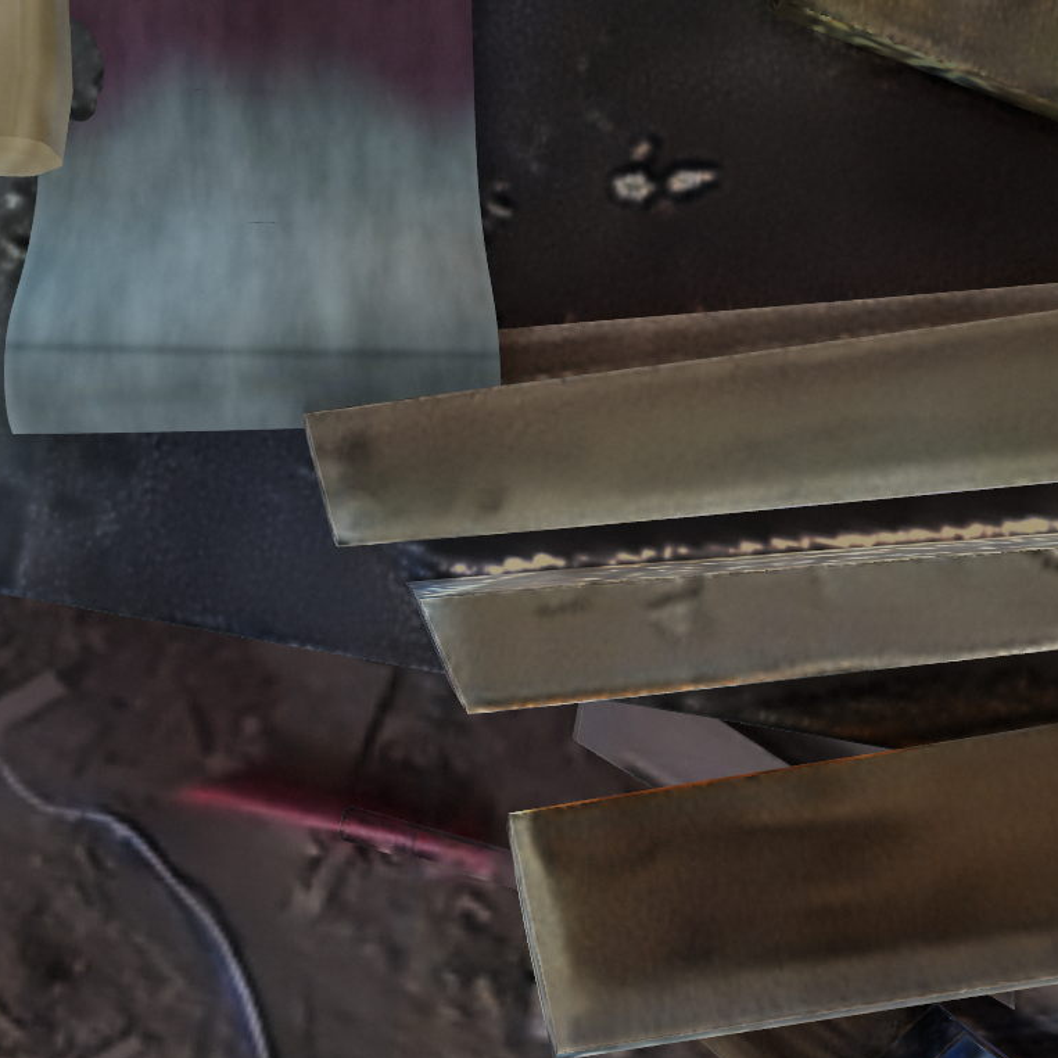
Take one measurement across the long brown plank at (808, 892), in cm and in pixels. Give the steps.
Physical span ≈ 5.0 cm
Endpoints: (788, 766), (828, 1019)
Span in pixels = √((828 − 788)² + (1019 − 766)²) = 256 px
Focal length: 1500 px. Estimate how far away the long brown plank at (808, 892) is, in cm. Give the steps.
Depth = focal length × physical span ÷ span in pixels = 1500 × 5.0 ÷ 256 = 29.3 cm
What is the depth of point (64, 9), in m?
0.248
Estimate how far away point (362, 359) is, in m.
0.277
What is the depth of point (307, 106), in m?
0.315
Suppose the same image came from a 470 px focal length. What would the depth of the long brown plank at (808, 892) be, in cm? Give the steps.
Depth = focal length × physical span ÷ span in pixels = 470 × 5.0 ÷ 256 = 9.2 cm
